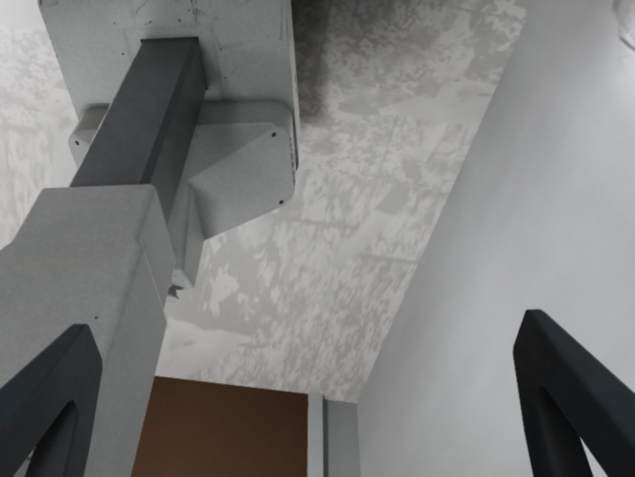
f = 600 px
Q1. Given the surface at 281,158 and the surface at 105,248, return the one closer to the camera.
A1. The surface at 105,248

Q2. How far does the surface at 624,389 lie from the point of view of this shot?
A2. 9.5 cm

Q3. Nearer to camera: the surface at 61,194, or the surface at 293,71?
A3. The surface at 61,194

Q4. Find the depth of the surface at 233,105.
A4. 134.3 cm

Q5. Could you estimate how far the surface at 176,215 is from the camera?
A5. 118.7 cm

